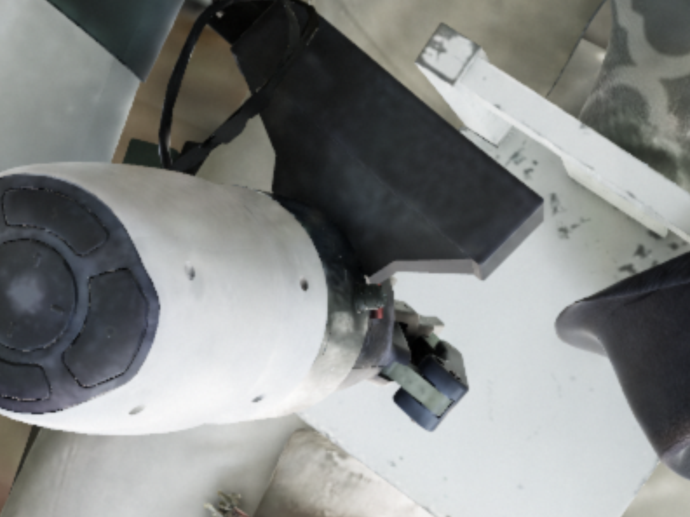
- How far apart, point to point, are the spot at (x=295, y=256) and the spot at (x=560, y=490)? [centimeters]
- about 62.3 centimeters
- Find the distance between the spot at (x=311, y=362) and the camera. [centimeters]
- about 49.5 centimeters
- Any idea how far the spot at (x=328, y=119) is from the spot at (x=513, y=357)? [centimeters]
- about 55.7 centimeters
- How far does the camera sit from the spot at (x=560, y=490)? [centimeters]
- about 105.6 centimeters
